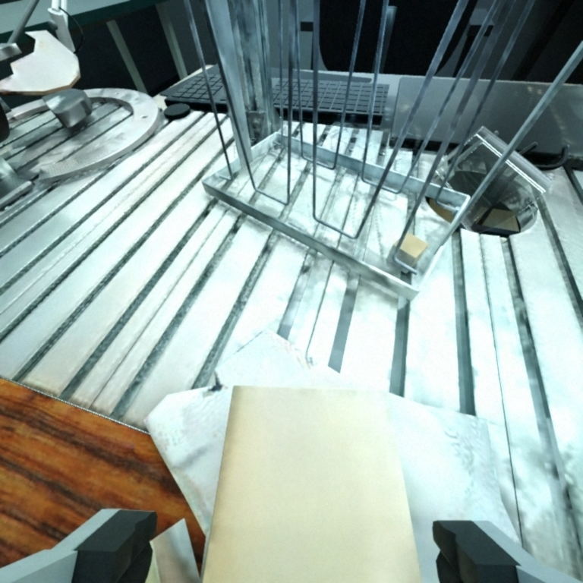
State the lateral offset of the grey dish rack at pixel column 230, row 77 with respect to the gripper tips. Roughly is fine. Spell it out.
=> six centimetres left
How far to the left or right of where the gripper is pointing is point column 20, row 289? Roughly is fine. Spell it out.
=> twenty-three centimetres left
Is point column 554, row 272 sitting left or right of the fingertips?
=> right
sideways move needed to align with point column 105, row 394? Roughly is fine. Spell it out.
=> twelve centimetres left
